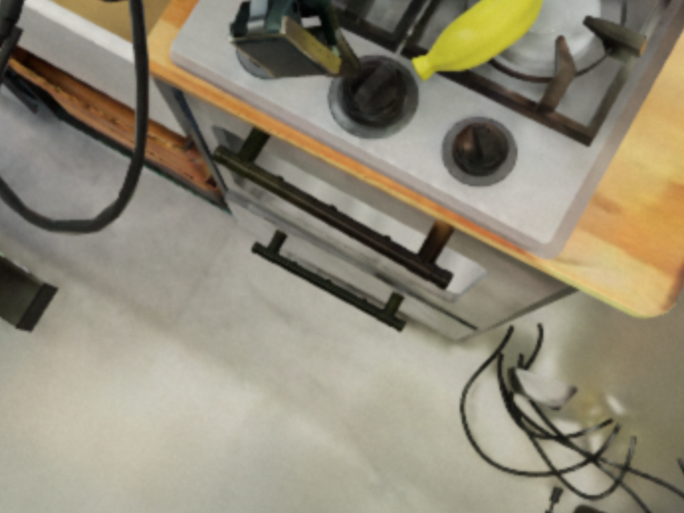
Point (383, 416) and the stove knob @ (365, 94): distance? 64.8 centimetres.
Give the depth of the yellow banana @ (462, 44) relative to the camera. 47.5 centimetres.
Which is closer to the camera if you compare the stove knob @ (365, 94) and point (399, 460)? The stove knob @ (365, 94).
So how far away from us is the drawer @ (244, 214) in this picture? 94.9 centimetres.
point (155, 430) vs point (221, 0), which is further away Point (155, 430).
